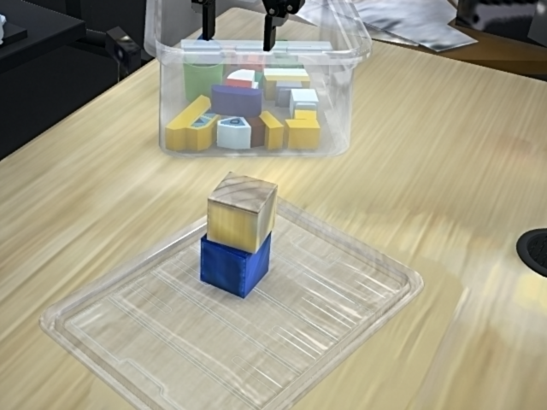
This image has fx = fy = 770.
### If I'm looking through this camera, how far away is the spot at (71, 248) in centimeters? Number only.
78.6

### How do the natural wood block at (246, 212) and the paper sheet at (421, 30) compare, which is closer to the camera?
natural wood block

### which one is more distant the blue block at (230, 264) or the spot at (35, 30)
spot at (35, 30)

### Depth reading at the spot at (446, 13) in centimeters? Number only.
144.3

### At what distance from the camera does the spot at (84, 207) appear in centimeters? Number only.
84.4

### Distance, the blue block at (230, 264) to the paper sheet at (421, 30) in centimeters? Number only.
79.5

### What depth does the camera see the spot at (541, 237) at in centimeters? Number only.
85.0

